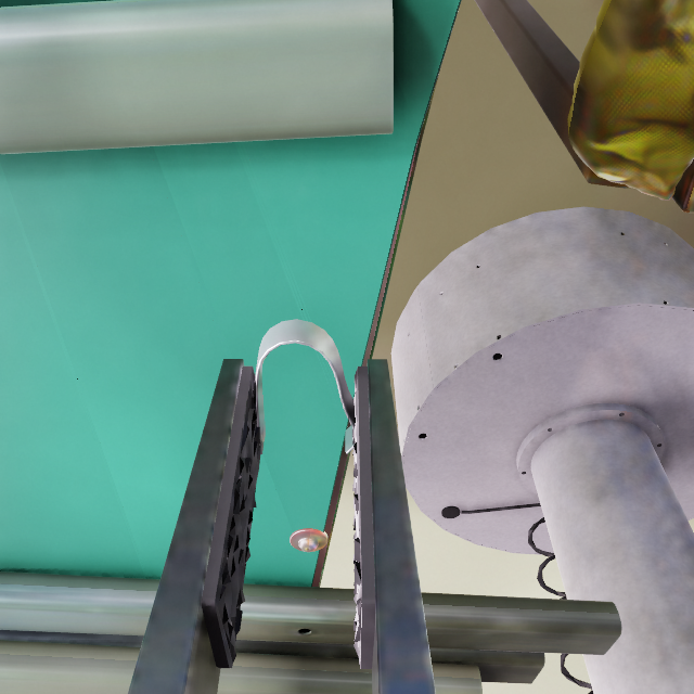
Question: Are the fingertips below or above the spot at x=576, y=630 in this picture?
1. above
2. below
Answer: 1.

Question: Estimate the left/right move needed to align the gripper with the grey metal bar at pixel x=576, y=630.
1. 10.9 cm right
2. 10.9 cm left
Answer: 1.

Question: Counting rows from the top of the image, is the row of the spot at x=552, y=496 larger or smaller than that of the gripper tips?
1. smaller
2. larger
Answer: 2.

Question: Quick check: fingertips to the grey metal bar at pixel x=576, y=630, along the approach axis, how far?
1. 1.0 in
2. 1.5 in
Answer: 2.

